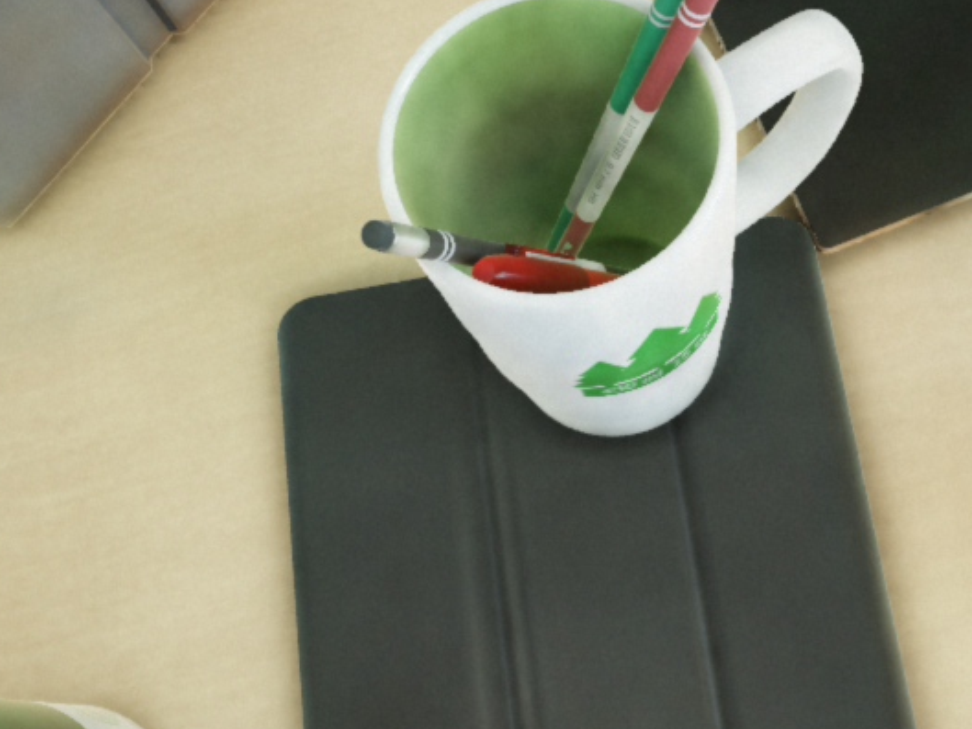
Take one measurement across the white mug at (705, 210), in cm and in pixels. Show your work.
Physical size ≈ 12.4 cm
Endpoints: (503, 372), (859, 89)
Size in pixels = √((859 − 503)² + (372 − 89)²) = 455 px
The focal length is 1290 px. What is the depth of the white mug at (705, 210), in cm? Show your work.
Distance = focal length × physical size / size in pixels = 1290 × 12.4 / 455 = 35.2 cm
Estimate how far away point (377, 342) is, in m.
0.457
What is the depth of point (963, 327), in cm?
44.6
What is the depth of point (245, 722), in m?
0.435
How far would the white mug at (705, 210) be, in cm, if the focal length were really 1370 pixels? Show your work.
Distance = focal length × physical size / size in pixels = 1370 × 12.4 / 455 = 37.3 cm
